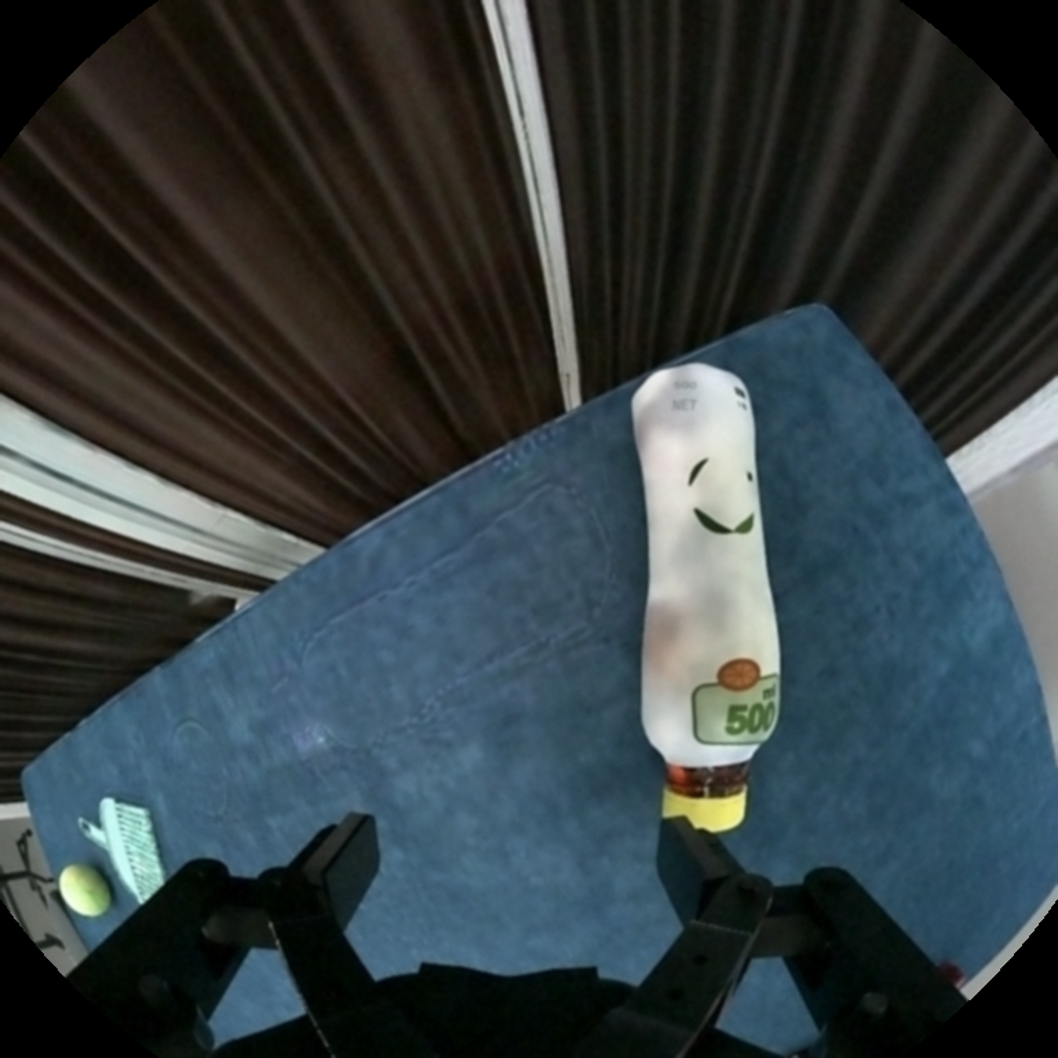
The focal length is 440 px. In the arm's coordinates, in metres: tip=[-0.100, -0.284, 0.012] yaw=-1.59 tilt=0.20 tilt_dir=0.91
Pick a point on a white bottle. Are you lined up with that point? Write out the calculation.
White bottle: at (689, 671)
Where the gripper would land: (554, 758)
Offset right in the image ~ 0.060 m
Offset up in the image ~ 0.050 m
Image right, in the arm's axes = (cos(yaw), sin(yaw)) = (cos(-1.59), sin(-1.59)) = (-0.019, -1.000)
Image up, in the arm's axes = (-sin(yaw), cos(yaw)) = (1.000, -0.019)
Move = offset right * image right + offset up * image up = 0.060 * (-0.019, -1.000) + 0.050 * (1.000, -0.019) = (0.049, -0.061) m
Goal = tip + move = (-0.100, -0.284) + (0.049, -0.061) = (-0.051, -0.345) m
Distance to move = sqrt(0.049**2 + (-0.061)**2) = 0.078 m
Lined up (within 0.02 m)? 0.078 >= 0.02, so no
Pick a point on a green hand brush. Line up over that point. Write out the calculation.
Green hand brush: at (132, 838)
Where the gripper would land: (554, 758)
Offset right in the image ~ -0.404 m
Offset up in the image ~ -0.170 m
Image right, in the arm's axes = (cos(yaw), sin(yaw)) = (cos(-1.59), sin(-1.59)) = (-0.019, -1.000)
Image up, in the arm's axes = (-sin(yaw), cos(yaw)) = (1.000, -0.019)
Move = offset right * image right + offset up * image up = -0.404 * (-0.019, -1.000) + (-0.170) * (1.000, -0.019) = (-0.162, 0.407) m
Goal = tip + move = (-0.100, -0.284) + (-0.162, 0.407) = (-0.262, 0.123) m
Distance to move = sqrt((-0.162)**2 + 0.407**2) = 0.438 m
Lined up before the move (within 0.02 m)? 0.438 >= 0.02, so no
